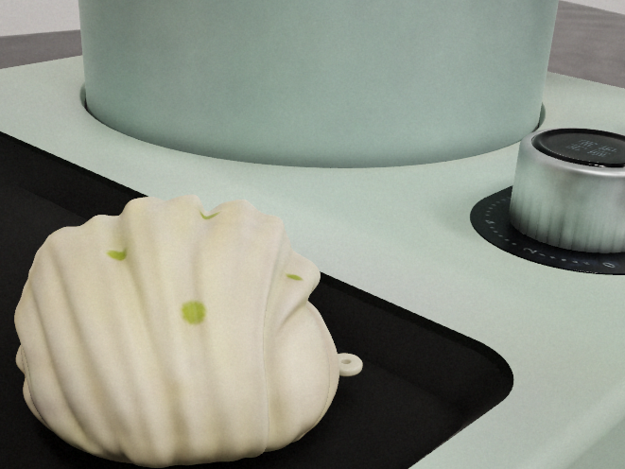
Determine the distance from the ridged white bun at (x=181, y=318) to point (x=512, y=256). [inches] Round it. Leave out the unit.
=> 4
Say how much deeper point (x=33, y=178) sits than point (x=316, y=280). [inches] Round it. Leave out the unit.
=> 4
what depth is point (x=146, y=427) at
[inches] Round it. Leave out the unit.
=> 5
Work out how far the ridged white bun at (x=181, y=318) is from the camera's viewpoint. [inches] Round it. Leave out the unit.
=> 5
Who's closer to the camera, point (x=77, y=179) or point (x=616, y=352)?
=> point (x=616, y=352)
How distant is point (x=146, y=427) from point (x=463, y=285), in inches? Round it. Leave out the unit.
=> 3
